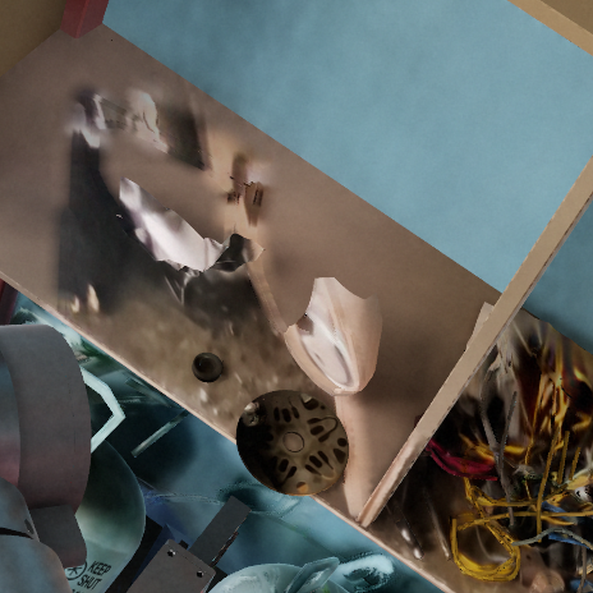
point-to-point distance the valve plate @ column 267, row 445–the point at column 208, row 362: 10 cm
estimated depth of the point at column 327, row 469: 144 cm
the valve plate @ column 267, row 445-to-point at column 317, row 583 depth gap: 41 cm
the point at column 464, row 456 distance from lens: 149 cm
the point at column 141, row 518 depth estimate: 195 cm
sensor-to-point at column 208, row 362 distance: 148 cm
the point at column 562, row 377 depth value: 155 cm
